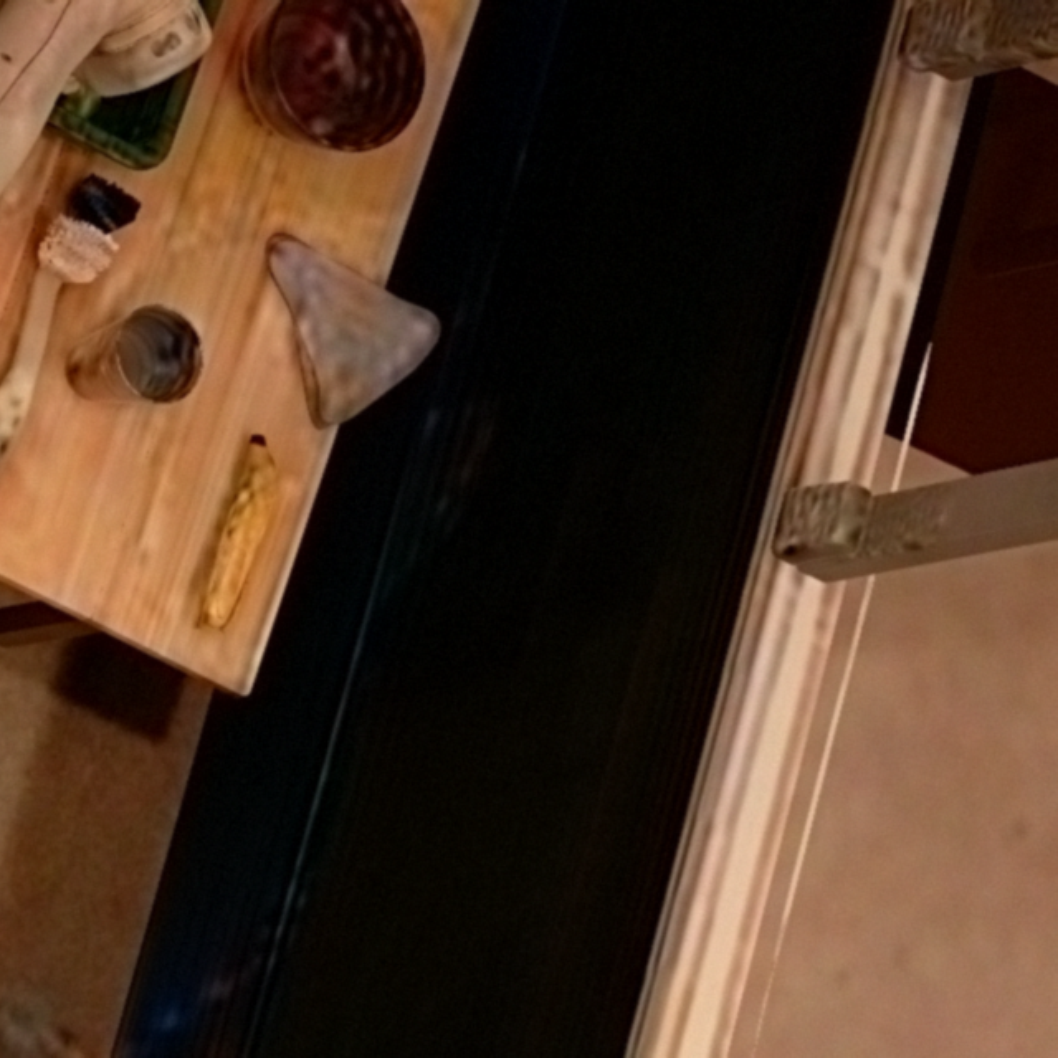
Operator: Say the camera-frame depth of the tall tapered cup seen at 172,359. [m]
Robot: Depth: 4.44 m.
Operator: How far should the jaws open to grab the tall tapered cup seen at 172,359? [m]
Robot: About 0.07 m, judging by the image.
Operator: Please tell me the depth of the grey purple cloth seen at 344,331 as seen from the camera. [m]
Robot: Roughly 4.59 m from the viewpoint.
